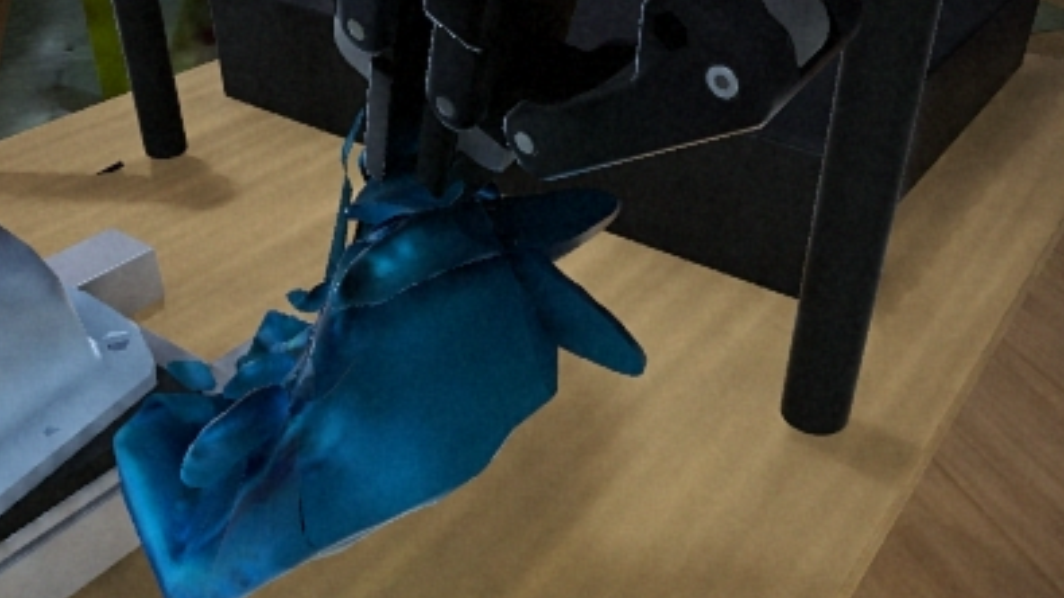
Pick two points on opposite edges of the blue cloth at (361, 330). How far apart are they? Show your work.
Actual size: about 13.6 cm
Edge pixels: (120, 481), (588, 188)
Size in pixels = sqrt((588 - 120)^2 + (481 - 188)^2) = 552 px
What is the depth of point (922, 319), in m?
0.57
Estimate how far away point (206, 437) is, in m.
0.24
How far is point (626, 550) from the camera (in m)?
0.43
